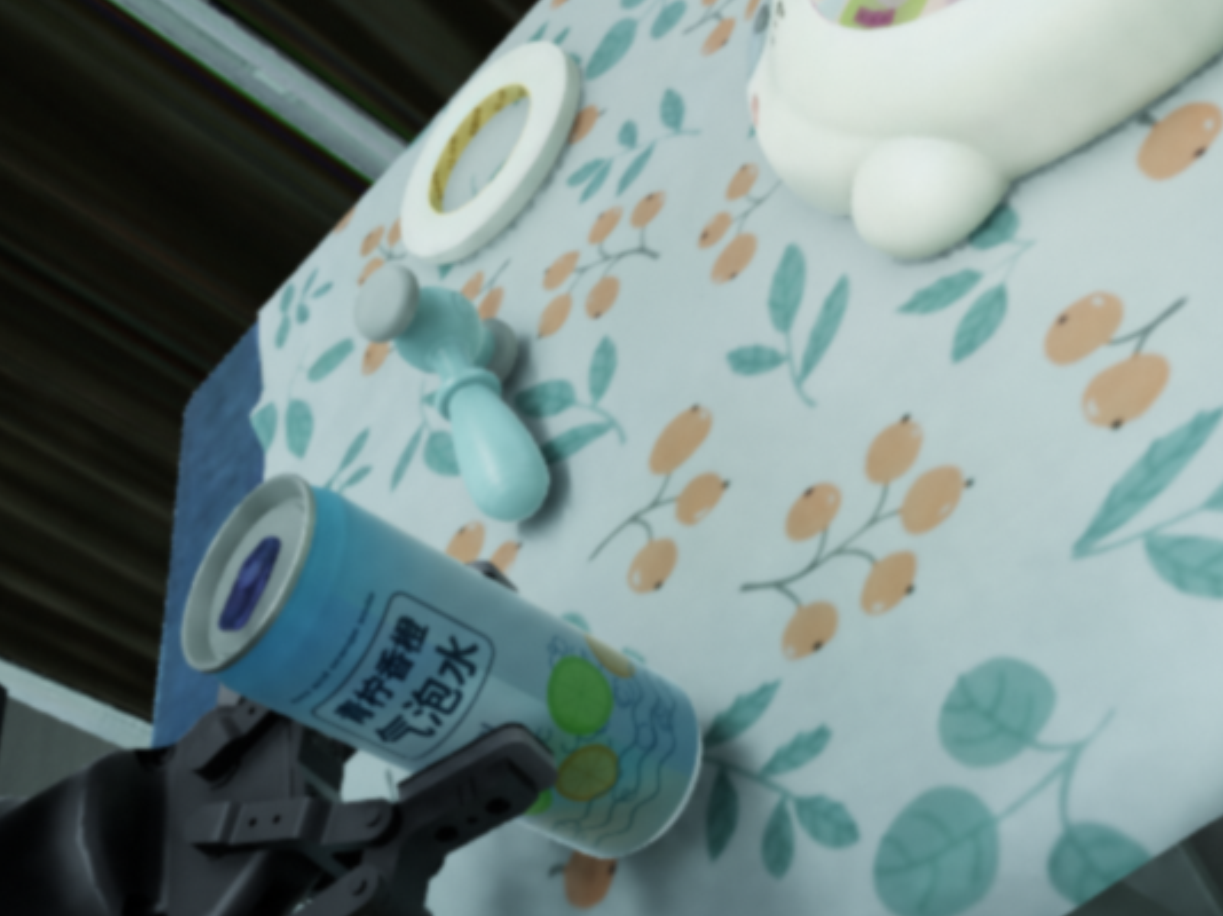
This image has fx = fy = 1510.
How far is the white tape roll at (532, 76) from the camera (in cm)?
74.9
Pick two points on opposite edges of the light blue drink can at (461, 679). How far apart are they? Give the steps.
Physical span ≈ 14.9 cm
Edges: (206, 552), (690, 794)
Span in pixels = sqrt((690 - 206)^2 + (794 - 552)^2) = 541 px
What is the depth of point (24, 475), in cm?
111.9
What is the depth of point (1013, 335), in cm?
43.8
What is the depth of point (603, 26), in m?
0.755
